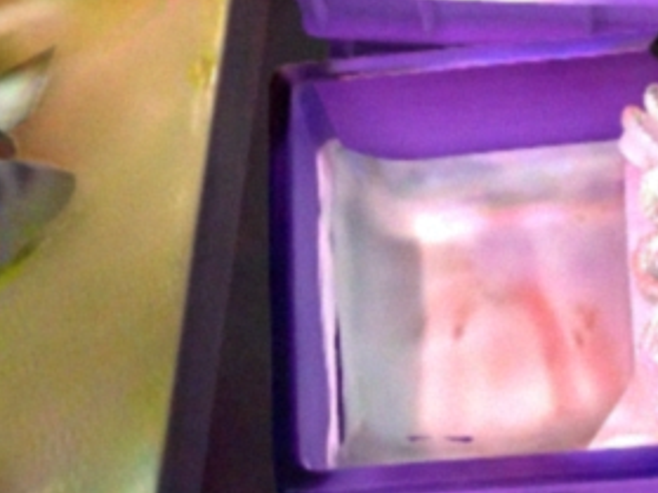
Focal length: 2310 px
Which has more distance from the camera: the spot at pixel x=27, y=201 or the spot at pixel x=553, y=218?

the spot at pixel x=553, y=218

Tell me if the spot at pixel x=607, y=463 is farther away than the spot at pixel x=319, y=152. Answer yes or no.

no

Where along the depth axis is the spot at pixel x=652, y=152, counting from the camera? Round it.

around 1.9 m

